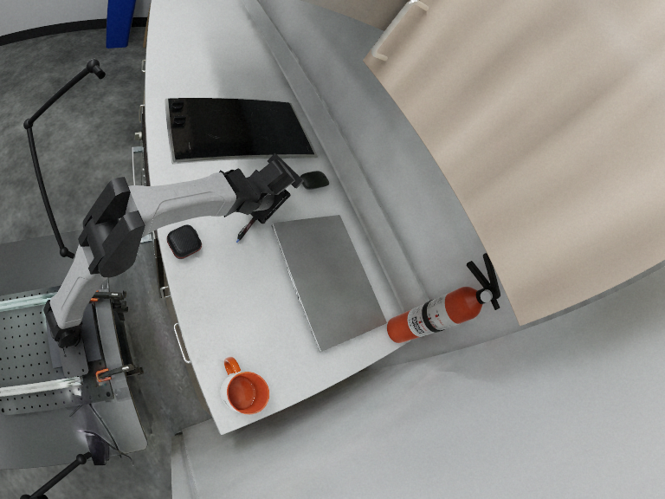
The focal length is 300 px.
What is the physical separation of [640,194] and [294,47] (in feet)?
4.42

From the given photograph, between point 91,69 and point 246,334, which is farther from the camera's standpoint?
point 246,334

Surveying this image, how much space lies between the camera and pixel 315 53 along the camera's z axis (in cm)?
100.6

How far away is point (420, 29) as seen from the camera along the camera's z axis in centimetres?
31.3

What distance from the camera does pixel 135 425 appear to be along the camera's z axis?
1.658 ft

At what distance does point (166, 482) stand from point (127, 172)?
1719mm

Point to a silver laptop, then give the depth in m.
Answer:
[346, 287], 0.799 m

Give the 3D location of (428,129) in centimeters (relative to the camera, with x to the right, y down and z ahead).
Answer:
(12.5, -15.6, 35.0)

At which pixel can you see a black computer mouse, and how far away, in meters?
[317, 179], 0.914 meters

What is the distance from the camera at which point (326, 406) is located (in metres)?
0.74

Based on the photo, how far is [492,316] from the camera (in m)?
0.67

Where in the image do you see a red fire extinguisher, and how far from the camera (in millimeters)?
(454, 304), 633 millimeters

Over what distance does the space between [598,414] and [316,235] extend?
2.463 ft

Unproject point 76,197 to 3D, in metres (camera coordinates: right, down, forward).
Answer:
(-1.479, -0.298, 1.241)

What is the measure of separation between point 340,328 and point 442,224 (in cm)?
38.0

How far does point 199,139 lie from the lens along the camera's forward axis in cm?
78.8

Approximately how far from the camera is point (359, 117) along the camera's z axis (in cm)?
90.4

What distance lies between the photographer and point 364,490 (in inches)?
10.30

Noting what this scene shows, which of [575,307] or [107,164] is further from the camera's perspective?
[107,164]

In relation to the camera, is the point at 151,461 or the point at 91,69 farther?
the point at 151,461
